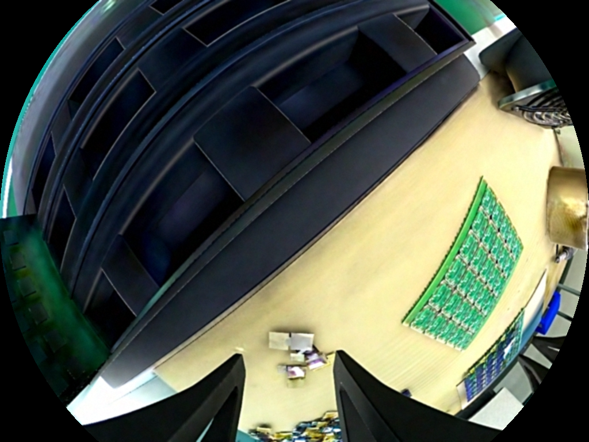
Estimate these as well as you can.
Q: What is the depth value of the component near 277,338?
A: approx. 10.2 centimetres
Q: What is the depth value of the dark rectangular tray near 202,208?
A: approx. 8.9 centimetres
Q: What is the depth value of point 416,122?
A: approx. 8.4 centimetres
Q: What is the depth value of the green circuit board panel near 470,283?
A: approx. 10.2 centimetres
Q: What is the depth value of point 155,281?
A: approx. 6.8 centimetres
Q: What is the depth value of point 293,79?
A: approx. 6.9 centimetres
Q: What is the distance between the camera and point 436,200?
A: approx. 9.8 centimetres
